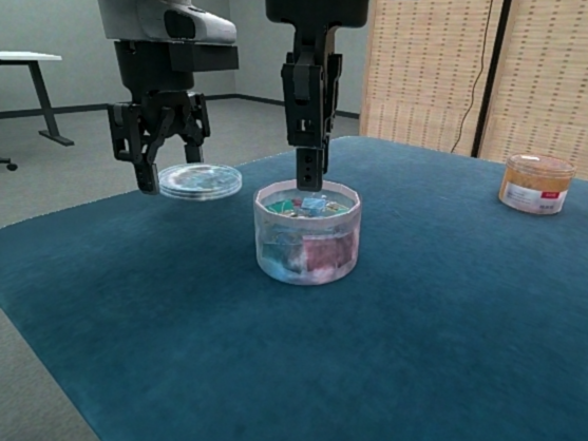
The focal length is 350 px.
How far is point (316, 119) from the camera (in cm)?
23.7
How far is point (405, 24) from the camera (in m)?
1.17
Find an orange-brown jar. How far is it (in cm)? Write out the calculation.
Location: (550, 196)
Edges: (530, 212), (537, 177)
Size in pixels = √((537 − 530)² + (212 − 177)²) = 36 px
Real size ≈ 4.8 cm
Distance from the camera = focal length × real size / size in pixels = 350 × 4.8 / 36 = 46.7 cm
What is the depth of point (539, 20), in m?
0.97
